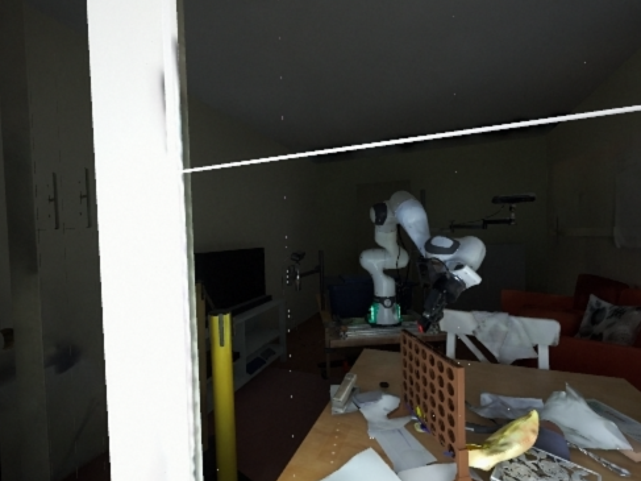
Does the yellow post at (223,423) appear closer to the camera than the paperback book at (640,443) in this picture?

No.

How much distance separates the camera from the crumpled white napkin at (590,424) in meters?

0.713 meters.

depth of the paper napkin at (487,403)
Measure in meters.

0.854 meters.

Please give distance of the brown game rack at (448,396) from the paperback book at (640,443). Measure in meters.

0.493 meters.

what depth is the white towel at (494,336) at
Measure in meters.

1.193 meters.

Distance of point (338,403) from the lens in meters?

0.859 meters.

